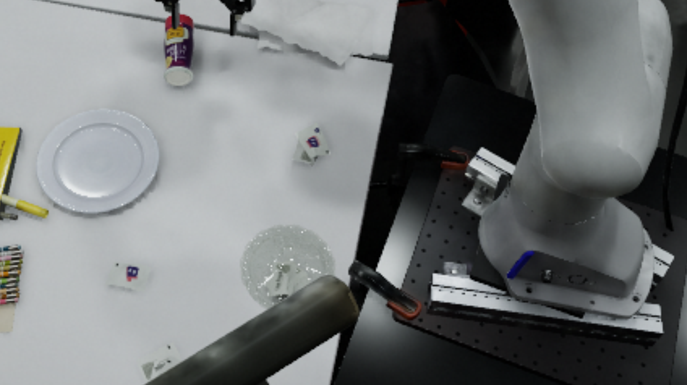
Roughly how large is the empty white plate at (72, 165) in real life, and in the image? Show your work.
True span ~ 19.0 cm
Edges: (35, 160), (158, 160)
Span in pixels = 158 - 35 = 123 px
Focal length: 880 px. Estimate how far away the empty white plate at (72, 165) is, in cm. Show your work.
Depth = focal length * true span / span in pixels = 880 * 19.0 / 123 = 135.9 cm
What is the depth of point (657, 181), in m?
1.313
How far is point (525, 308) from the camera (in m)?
1.139
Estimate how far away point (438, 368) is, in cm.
115.4
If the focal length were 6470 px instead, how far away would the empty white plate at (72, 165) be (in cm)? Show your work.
Depth = focal length * true span / span in pixels = 6470 * 19.0 / 123 = 999.4 cm
